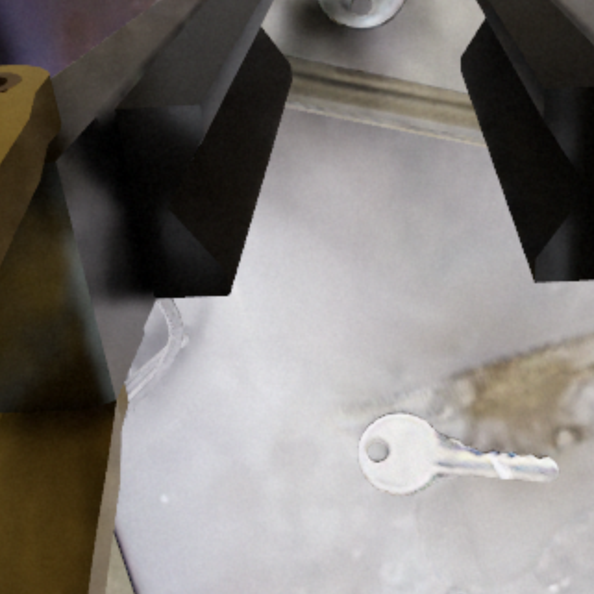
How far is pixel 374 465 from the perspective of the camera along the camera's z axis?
21.5 centimetres

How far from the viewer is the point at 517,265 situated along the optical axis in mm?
204

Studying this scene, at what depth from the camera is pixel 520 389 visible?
0.210 metres

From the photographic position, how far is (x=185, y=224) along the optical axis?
73 mm

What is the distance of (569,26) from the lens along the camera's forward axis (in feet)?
0.253

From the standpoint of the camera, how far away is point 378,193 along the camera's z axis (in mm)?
205

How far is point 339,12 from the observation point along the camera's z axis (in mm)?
160

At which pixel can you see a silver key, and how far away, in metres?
(419, 452), 0.213 metres

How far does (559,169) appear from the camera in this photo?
0.074 metres
